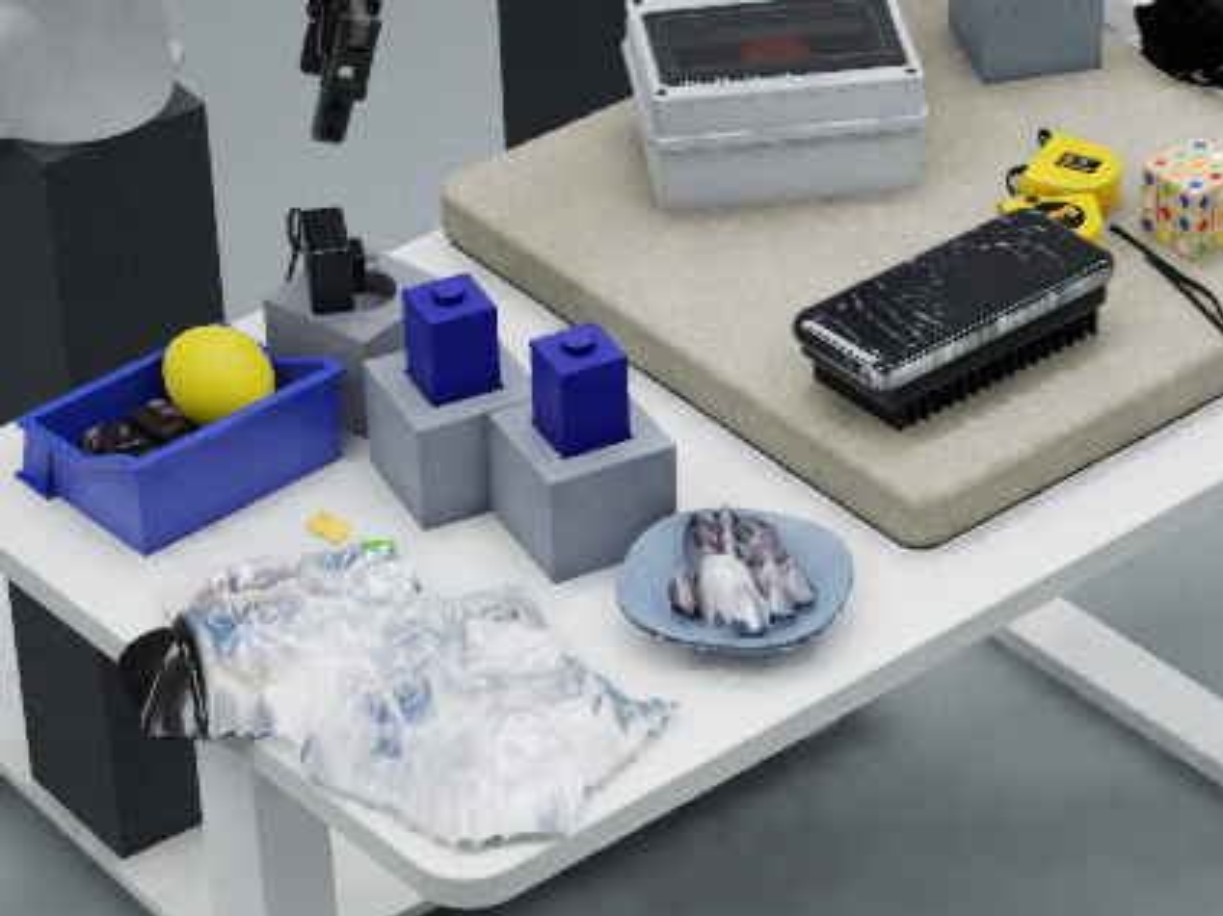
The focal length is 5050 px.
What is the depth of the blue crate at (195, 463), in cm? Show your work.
True span ~ 20.4 cm
Edge pixels: (60, 496), (340, 364)
Span in the image = sqrt((340 - 60)**2 + (496 - 364)**2) = 310 px
Distance = focal length * true span / span in the image = 5050 * 20.4 / 310 = 332.3 cm
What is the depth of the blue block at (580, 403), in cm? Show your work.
True span ~ 8.2 cm
Edge pixels: (576, 327), (583, 453)
Span in the image = sqrt((583 - 576)**2 + (453 - 327)**2) = 126 px
Distance = focal length * true span / span in the image = 5050 * 8.2 / 126 = 328.7 cm
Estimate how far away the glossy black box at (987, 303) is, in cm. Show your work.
True span ~ 21.0 cm
Edge pixels: (827, 384), (1101, 247)
Span in the image = sqrt((1101 - 827)**2 + (384 - 247)**2) = 306 px
Distance = focal length * true span / span in the image = 5050 * 21.0 / 306 = 346.6 cm
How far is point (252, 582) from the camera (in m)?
3.226
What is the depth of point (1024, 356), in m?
3.376
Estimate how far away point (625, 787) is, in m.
3.100
